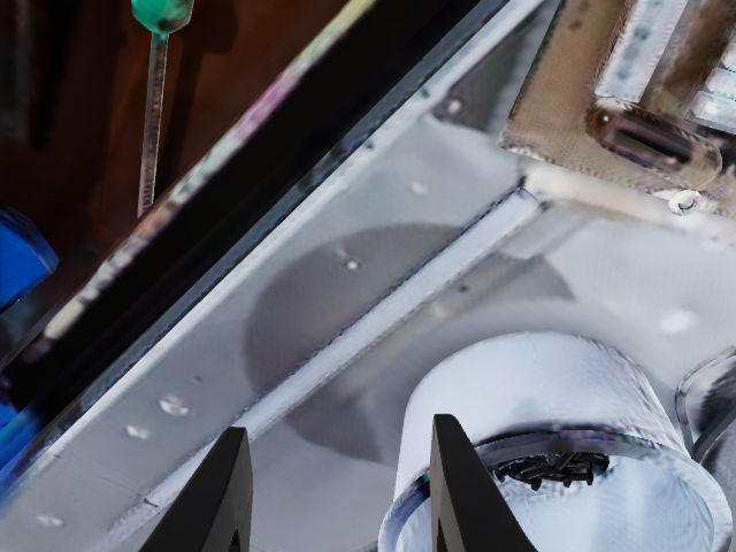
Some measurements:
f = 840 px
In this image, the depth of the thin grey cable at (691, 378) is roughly 0.268m.
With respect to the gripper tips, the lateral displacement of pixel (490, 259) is 0.039m right.
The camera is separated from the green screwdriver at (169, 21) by 0.207m.
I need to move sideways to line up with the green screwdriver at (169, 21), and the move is 0.045m left.
